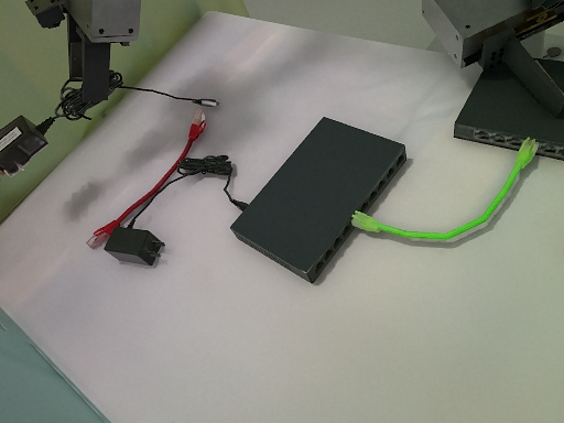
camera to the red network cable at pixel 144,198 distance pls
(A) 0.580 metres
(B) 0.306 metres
A
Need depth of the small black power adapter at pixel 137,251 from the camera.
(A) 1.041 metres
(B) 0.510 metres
B
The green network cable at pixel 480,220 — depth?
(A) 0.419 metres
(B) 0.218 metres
A
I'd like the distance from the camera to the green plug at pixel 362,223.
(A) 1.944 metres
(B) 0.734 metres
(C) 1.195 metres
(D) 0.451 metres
D
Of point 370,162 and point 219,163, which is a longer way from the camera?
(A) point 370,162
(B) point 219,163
B
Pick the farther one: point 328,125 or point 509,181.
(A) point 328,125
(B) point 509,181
A
